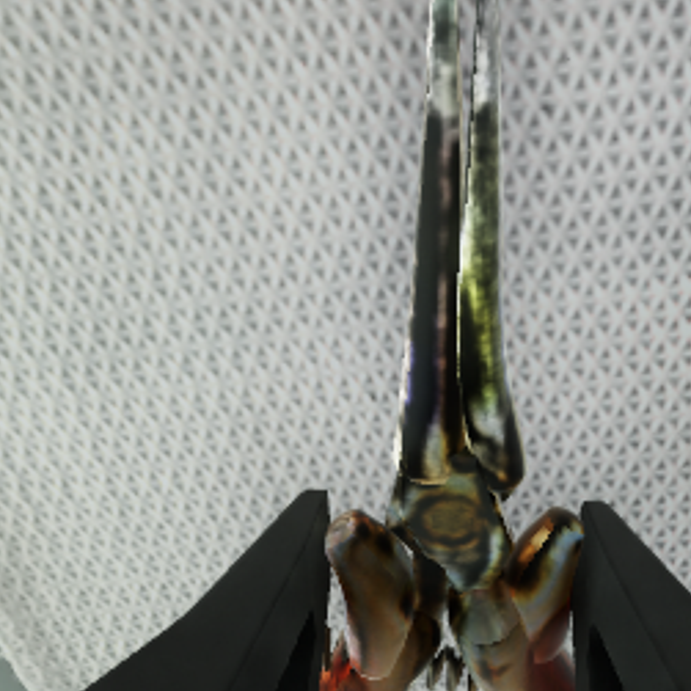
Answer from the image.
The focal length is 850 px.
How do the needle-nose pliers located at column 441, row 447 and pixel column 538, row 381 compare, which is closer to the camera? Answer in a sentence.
Between the needle-nose pliers located at column 441, row 447 and pixel column 538, row 381, the one that comes first in depth is the needle-nose pliers located at column 441, row 447.
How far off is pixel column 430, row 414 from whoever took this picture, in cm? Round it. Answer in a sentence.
Pixel column 430, row 414 is at a depth of 9 cm.
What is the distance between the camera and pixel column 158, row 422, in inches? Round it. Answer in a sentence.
Pixel column 158, row 422 sits 5 in from the camera.
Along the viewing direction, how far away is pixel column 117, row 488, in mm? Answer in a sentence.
From where the picture was taken, pixel column 117, row 488 is about 144 mm away.
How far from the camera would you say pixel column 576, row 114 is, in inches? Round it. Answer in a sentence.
In this image, the depth of pixel column 576, row 114 is roughly 4 in.
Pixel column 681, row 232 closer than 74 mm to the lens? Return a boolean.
False
